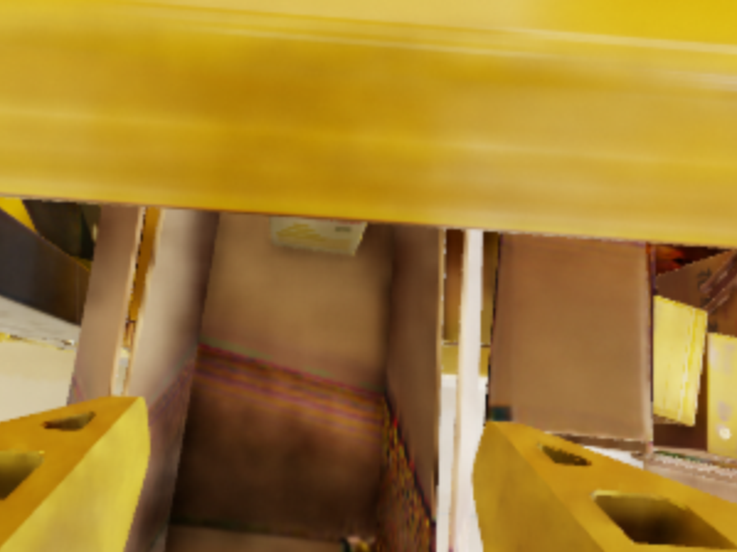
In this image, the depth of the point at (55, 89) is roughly 6.3 centimetres.
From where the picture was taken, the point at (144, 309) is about 24.8 centimetres away.
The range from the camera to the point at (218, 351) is 39.1 centimetres.
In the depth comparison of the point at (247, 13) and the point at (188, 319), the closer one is the point at (247, 13).
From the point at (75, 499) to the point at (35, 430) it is 1.3 centimetres.
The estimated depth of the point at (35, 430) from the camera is 6.9 centimetres.
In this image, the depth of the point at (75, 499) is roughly 6.3 centimetres.
